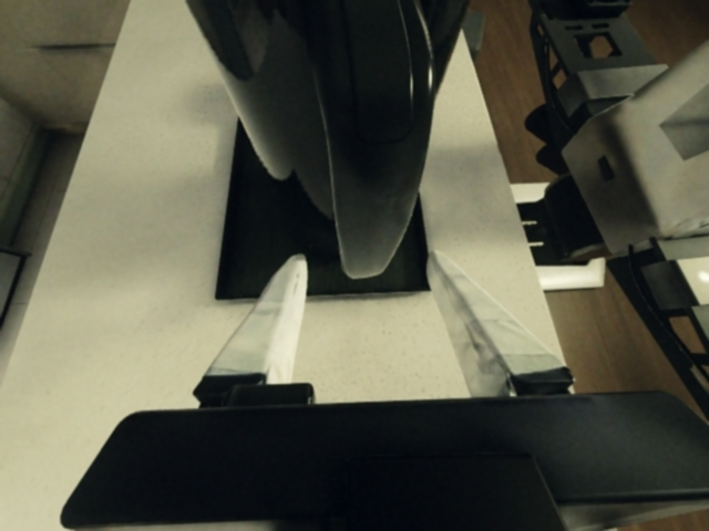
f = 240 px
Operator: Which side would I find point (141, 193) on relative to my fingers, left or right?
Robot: Left.
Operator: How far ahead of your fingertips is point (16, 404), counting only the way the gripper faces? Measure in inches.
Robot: 0.9 in.
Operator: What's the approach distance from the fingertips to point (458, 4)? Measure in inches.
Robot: 1.4 in.
